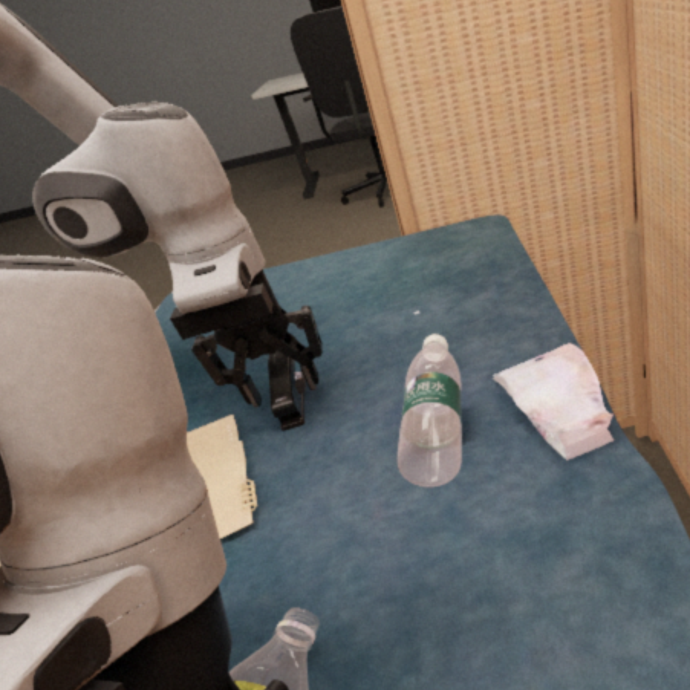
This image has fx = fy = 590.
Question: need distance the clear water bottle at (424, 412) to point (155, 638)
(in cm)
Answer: Approximately 32.1 centimetres.

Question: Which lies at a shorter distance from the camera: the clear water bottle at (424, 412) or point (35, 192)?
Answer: The clear water bottle at (424, 412), by the look of it.

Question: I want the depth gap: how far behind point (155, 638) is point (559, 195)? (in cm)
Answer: By about 84.0 centimetres.

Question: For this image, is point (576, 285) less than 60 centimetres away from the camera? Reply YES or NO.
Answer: NO

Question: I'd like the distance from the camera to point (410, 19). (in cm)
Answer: That's 103.1 centimetres.

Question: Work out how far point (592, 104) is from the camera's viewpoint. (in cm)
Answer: 105.9 centimetres.

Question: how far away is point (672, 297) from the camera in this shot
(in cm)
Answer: 103.1 centimetres from the camera.

